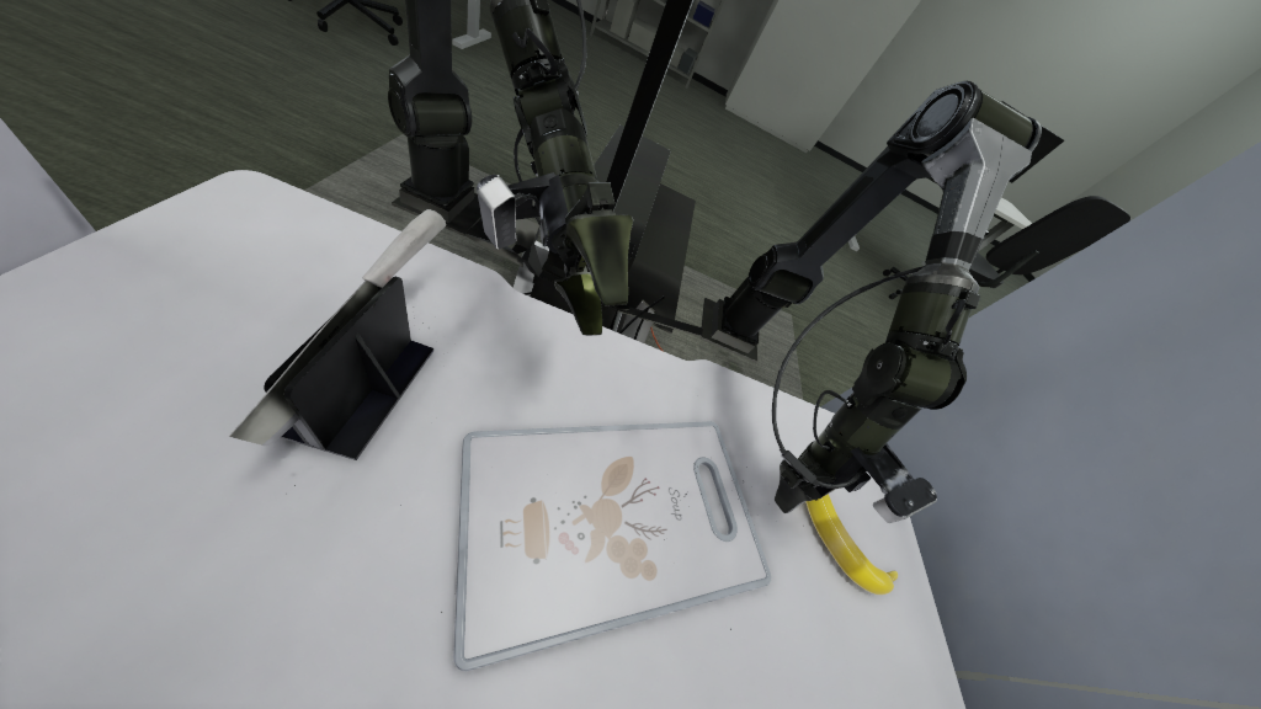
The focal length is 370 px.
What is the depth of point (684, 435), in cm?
54.4
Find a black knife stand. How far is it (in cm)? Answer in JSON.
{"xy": [388, 358], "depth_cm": 43.6}
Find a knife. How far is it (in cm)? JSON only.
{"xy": [260, 428], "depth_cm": 29.1}
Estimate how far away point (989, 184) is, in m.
0.339
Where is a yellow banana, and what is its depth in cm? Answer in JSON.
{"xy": [883, 580], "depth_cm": 49.8}
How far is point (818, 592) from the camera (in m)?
0.489
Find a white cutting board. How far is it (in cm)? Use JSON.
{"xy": [643, 513], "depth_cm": 45.4}
